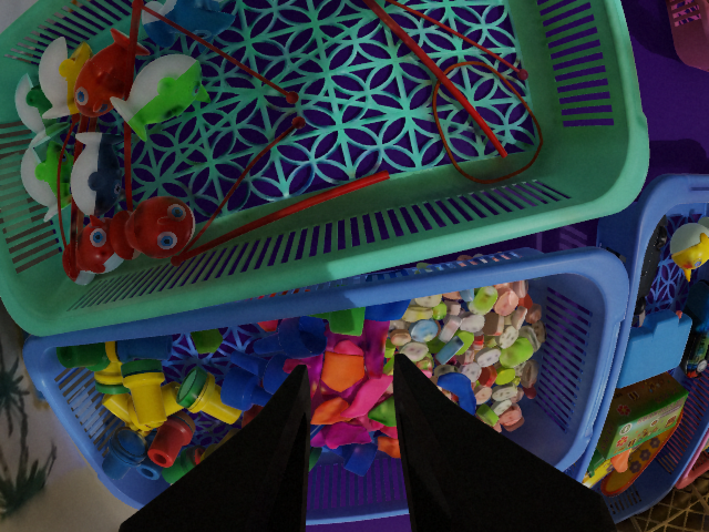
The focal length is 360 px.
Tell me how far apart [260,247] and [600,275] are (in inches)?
4.95

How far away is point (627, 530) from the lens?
0.624 ft

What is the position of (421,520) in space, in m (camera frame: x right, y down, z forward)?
(0.017, 0.065, 0.076)

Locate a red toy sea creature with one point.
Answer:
(152, 228)

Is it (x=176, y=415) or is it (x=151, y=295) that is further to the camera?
(x=176, y=415)

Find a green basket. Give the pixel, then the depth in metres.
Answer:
(614, 163), 0.103 metres

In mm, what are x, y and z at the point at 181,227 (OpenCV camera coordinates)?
(-67, -15, 127)

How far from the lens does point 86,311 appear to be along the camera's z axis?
114mm

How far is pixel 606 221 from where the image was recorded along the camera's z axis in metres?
0.139

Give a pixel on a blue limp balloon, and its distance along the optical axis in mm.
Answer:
(444,381), 157 mm

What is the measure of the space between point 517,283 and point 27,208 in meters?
0.233

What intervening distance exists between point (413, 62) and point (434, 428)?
0.418 feet

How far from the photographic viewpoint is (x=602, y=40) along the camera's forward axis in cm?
8.8

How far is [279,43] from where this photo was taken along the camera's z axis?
0.121m

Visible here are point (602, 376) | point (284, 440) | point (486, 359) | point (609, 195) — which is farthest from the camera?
point (486, 359)

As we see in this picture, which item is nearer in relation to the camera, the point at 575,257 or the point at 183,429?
the point at 575,257

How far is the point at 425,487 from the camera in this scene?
8.2 centimetres

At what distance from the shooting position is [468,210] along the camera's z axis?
12.0 cm

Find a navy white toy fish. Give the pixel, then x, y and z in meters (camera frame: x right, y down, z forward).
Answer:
(89,166), at (-0.109, -0.041, 0.116)

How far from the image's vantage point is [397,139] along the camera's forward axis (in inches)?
5.32

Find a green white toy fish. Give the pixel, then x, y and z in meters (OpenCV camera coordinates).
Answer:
(168, 85), at (-0.066, -0.064, 0.105)

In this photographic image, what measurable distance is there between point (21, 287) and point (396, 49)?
0.630 feet

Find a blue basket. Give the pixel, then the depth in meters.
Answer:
(588,283), 0.116 meters
